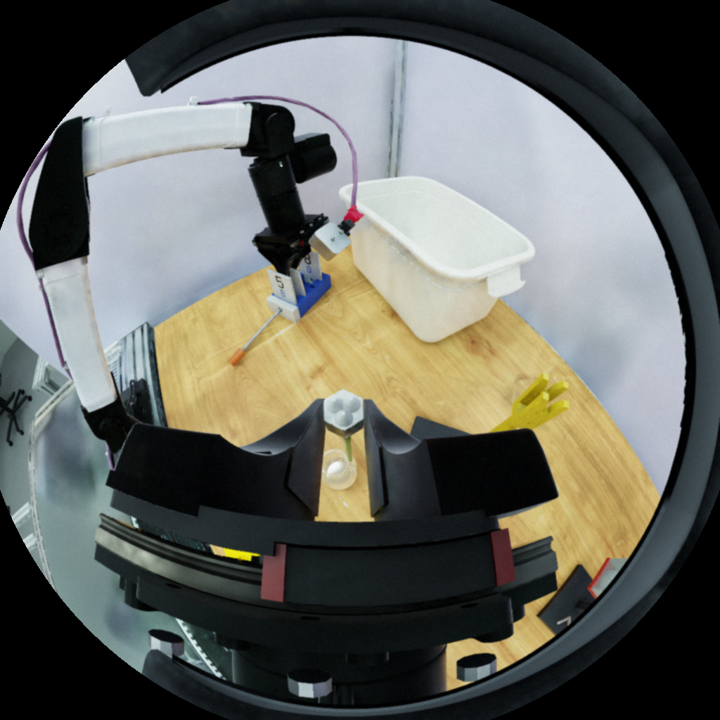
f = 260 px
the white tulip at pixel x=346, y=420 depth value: 12 cm
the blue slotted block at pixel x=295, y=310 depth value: 46 cm
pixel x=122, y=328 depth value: 45 cm
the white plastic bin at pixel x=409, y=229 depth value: 59 cm
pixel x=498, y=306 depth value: 51 cm
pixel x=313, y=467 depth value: 11 cm
